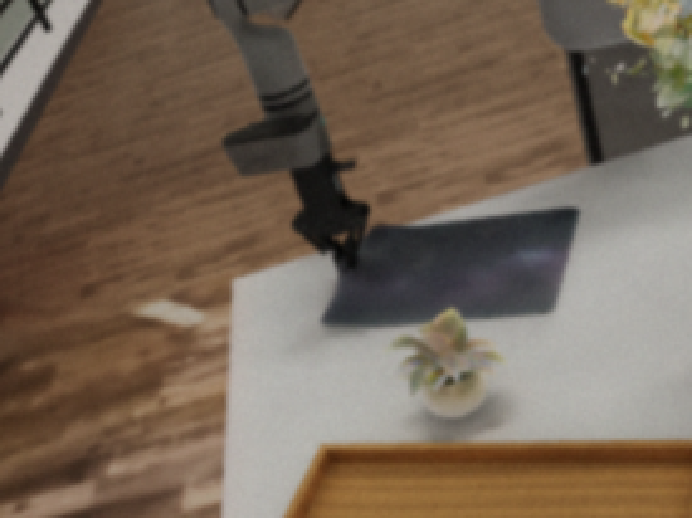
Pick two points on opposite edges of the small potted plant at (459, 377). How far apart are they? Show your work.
Actual size: about 7.9 cm
Edges: (418, 339), (483, 399)
Apparent size = sqrt((483 - 418)^2 + (399 - 339)^2) = 88 px
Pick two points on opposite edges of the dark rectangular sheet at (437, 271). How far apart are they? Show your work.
Actual size: about 26.0 cm
Edges: (337, 281), (568, 259)
Apparent size = sqrt((568 - 337)^2 + (281 - 259)^2) = 232 px
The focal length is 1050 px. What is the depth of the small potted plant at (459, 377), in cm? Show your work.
Distance from the camera = focal length * actual size / apparent size = 1050 * 7.9 / 88 = 94.3 cm
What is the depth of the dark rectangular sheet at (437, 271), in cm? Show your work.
Distance from the camera = focal length * actual size / apparent size = 1050 * 26.0 / 232 = 117.7 cm
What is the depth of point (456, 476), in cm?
88.8
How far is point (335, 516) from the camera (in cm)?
89.1
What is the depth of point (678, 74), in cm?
74.8
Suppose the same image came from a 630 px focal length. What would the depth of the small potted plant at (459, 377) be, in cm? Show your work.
Distance from the camera = focal length * actual size / apparent size = 630 * 7.9 / 88 = 56.6 cm
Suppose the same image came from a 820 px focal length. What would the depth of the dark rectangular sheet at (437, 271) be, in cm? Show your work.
Distance from the camera = focal length * actual size / apparent size = 820 * 26.0 / 232 = 91.9 cm
